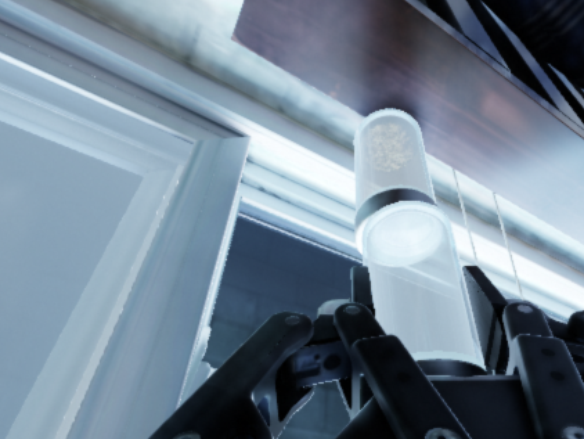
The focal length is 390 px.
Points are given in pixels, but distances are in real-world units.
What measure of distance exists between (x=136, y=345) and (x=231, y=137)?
16.8 centimetres

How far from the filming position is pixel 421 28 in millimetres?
210

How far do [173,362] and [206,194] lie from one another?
0.353 feet

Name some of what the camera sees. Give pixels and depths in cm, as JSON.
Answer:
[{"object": "clear bottle", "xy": [386, 153], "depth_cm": 20.7}]

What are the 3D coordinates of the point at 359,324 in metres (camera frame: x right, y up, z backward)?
(0.020, -0.032, -0.108)

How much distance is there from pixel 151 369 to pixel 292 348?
0.292 feet

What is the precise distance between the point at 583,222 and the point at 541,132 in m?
0.104

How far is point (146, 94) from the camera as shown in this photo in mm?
286

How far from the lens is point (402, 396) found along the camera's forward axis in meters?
0.073

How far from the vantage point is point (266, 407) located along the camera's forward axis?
0.096 m

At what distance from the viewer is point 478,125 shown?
24.1cm

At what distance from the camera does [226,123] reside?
0.999 ft

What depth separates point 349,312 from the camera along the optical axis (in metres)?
0.115

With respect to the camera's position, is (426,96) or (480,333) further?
(426,96)

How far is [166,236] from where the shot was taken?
0.216 m

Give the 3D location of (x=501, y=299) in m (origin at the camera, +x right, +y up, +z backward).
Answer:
(0.073, -0.028, -0.122)
